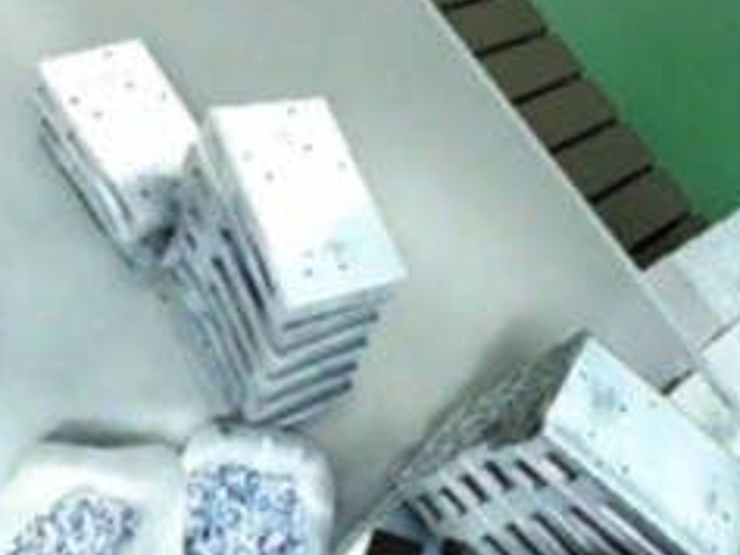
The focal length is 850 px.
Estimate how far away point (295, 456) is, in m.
0.560
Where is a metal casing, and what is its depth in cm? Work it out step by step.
Position in the image: (675, 500)
Endpoints: (553, 393), (739, 550)
Apparent span = sqrt((739 - 553)**2 + (550 - 393)**2) = 243 px
Real span ~ 13.7 cm
Distance = focal length * real span / apparent span = 850 * 13.7 / 243 = 47.9 cm
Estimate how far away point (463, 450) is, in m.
0.529
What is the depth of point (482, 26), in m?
1.994
